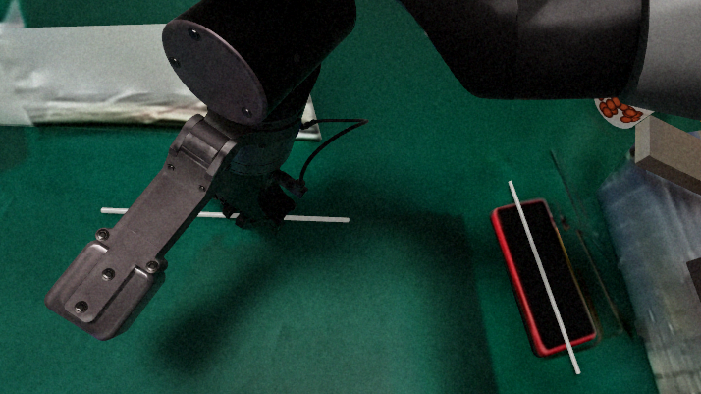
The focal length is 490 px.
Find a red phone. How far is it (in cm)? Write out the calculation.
Position in the image: (525, 289)
Edge pixels: (501, 206), (551, 354)
Span in pixels = √((551 − 501)² + (354 − 206)²) = 156 px
True span ≈ 16.4 cm
Distance from the camera = focal length × true span / span in pixels = 490 × 16.4 / 156 = 51.5 cm
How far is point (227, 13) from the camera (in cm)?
20.8
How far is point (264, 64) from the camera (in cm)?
21.1
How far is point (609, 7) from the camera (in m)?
0.195
